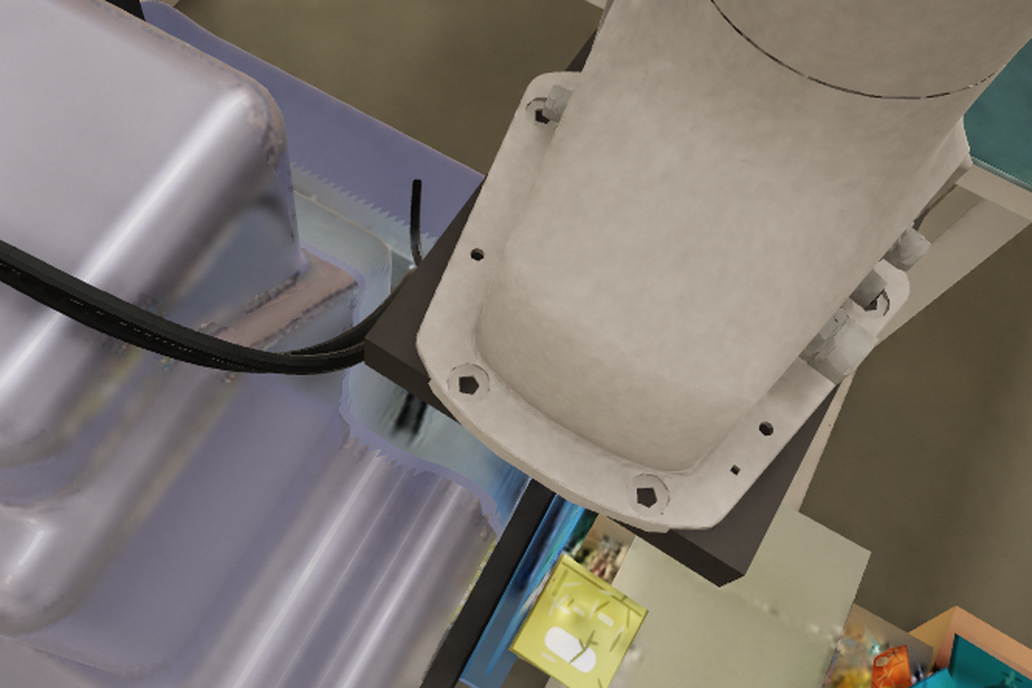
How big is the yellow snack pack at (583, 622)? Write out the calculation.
Real size ≈ 10.0 cm
Endpoints: (553, 677), (606, 582)
Size in pixels = sqrt((606 - 553)^2 + (677 - 582)^2) = 109 px
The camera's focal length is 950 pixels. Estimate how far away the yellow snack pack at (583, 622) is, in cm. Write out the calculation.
Distance = focal length * real size / size in pixels = 950 * 10.0 / 109 = 87.2 cm
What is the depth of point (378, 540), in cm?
72.0
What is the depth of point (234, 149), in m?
0.41
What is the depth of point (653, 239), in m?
0.31
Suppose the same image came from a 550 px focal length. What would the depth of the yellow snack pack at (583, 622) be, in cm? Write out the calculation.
Distance = focal length * real size / size in pixels = 550 * 10.0 / 109 = 50.5 cm
